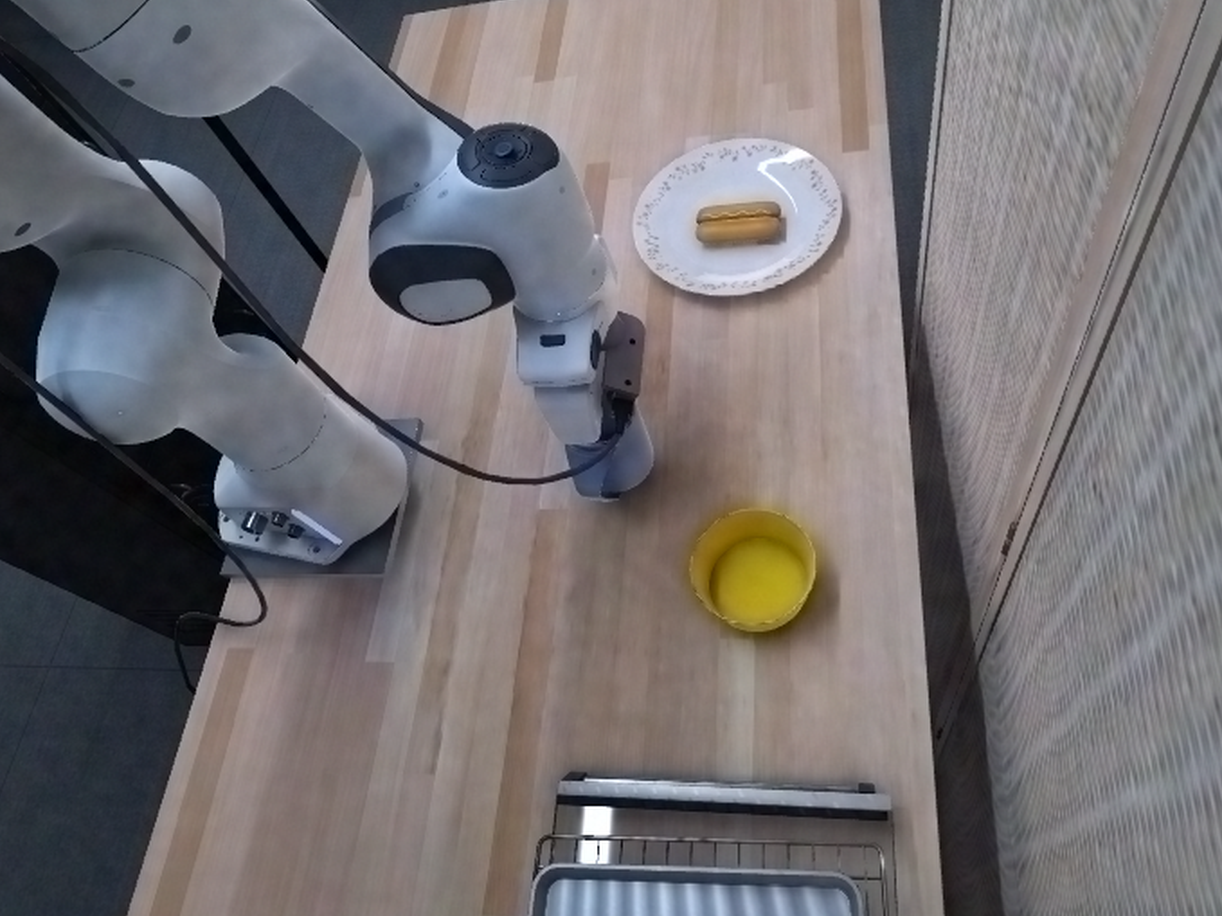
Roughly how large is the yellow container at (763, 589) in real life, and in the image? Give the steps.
Real span ≈ 12.2 cm
Edges: (725, 622), (780, 513)
Span in pixels = √((780 - 725)² + (622 - 513)²) = 122 px
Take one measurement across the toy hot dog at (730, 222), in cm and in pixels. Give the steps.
Real span ≈ 9.9 cm
Edges: (696, 225), (778, 219)
Span in pixels = √((778 - 696)² + (225 - 219)²) = 82 px
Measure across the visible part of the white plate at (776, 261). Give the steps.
Real span ≈ 25.5 cm
Edges: (633, 217), (840, 217)
Span in pixels = 840 - 633 = 207 px
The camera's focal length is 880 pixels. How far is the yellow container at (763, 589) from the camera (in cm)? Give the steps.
Distance = focal length × real span / span in pixels = 880 × 12.2 / 122 = 88.0 cm
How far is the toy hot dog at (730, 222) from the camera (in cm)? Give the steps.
Distance = focal length × real span / span in pixels = 880 × 9.9 / 82 = 106.2 cm
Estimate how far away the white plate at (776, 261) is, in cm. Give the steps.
Distance = focal length × real span / span in pixels = 880 × 25.5 / 207 = 108.4 cm
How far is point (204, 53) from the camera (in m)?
0.49
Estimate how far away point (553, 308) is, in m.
0.71
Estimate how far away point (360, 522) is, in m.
0.95
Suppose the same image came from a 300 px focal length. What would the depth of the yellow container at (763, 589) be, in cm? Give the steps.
Distance = focal length × real span / span in pixels = 300 × 12.2 / 122 = 30.0 cm
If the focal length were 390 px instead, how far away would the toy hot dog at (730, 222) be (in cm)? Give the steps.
Distance = focal length × real span / span in pixels = 390 × 9.9 / 82 = 47.1 cm
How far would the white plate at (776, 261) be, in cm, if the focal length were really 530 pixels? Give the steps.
Distance = focal length × real span / span in pixels = 530 × 25.5 / 207 = 65.3 cm
